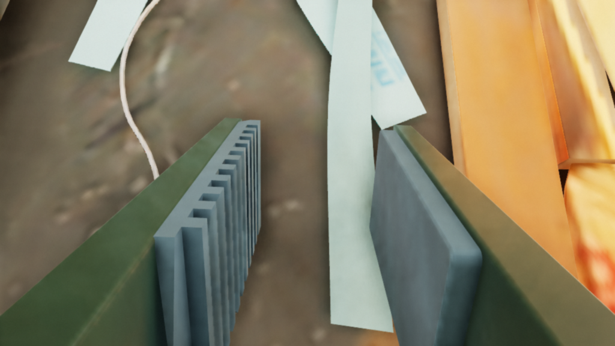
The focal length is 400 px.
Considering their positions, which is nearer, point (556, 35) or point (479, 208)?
point (479, 208)

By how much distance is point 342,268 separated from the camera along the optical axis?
3.55 inches

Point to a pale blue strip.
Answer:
(112, 37)

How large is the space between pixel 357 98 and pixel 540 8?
0.182ft

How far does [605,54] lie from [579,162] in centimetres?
2.5

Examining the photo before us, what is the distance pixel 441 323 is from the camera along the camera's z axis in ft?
0.132

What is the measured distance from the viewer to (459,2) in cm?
10.7

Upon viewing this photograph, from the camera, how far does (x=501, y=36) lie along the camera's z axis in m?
0.104

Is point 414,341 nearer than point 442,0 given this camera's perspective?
Yes

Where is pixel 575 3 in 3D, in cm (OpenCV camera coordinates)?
(7.2, -4.5, 10.7)

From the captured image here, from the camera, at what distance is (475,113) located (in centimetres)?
9.7

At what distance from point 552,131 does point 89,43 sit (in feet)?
0.405

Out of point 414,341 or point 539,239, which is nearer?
point 414,341

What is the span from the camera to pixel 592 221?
88 millimetres

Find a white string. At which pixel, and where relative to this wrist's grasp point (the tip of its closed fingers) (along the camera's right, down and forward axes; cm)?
[150, 154], offset (-4.1, -0.6, 1.5)

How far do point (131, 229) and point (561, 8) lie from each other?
11.9 centimetres

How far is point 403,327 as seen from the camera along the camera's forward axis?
5.4 cm

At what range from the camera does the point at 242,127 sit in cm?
7.4

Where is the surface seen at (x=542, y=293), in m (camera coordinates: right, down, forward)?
(0.018, 0.009, 0.031)
